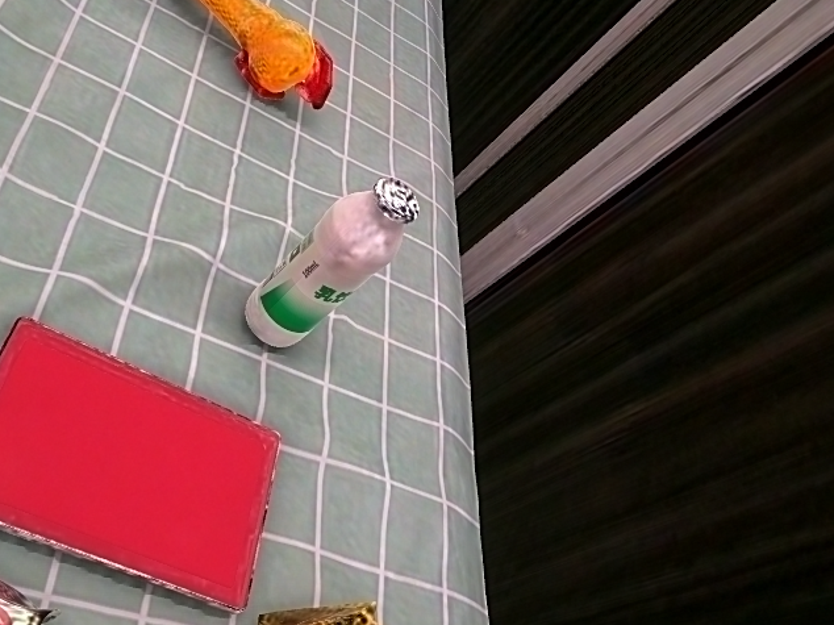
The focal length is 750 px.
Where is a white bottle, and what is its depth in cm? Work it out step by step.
Position in the image: (324, 251)
Edge pixels: (296, 246), (347, 297)
Size in pixels = √((347 - 296)² + (297 - 246)²) = 72 px
True size ≈ 3.5 cm
Depth = focal length × true size / size in pixels = 750 × 3.5 / 72 = 36.5 cm
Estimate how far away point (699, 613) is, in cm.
72.5
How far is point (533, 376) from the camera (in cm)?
77.5
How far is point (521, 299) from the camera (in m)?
0.76
